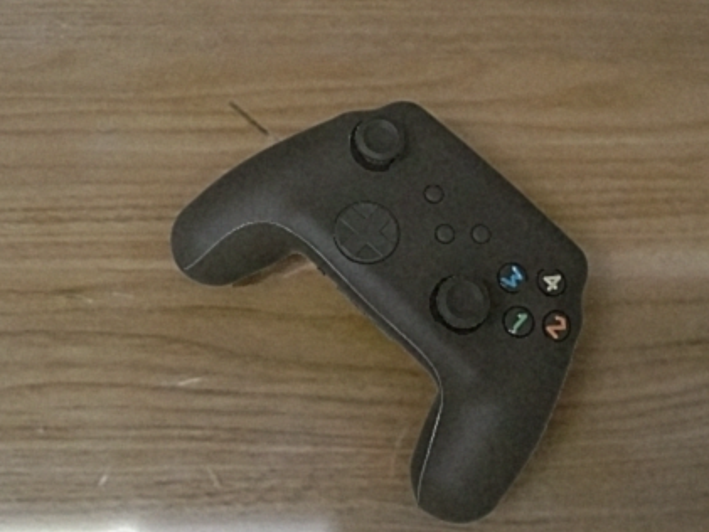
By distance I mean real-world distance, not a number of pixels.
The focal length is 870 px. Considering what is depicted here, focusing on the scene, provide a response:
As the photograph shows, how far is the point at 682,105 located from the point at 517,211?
0.378ft

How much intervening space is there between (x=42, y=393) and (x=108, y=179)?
8.7 cm

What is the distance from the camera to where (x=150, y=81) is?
359mm

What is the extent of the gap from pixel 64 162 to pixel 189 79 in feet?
0.201

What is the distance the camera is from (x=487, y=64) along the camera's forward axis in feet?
1.221

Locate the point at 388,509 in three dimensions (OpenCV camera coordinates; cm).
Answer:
(1.2, 9.0, 33.2)

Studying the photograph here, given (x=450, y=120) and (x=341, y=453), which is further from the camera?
(x=450, y=120)

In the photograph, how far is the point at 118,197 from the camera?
34.8cm

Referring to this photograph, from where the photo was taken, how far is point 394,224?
0.306 metres

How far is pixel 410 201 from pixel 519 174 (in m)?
0.074

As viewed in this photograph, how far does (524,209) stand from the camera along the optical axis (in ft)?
1.034

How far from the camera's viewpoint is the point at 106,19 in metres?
0.363

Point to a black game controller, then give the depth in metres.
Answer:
(497, 329), 0.304 metres

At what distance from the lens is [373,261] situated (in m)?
0.302

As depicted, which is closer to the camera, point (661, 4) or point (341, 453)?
point (341, 453)

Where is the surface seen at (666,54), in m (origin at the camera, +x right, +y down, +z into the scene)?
(0.138, -0.094, 0.379)

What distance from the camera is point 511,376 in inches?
11.88
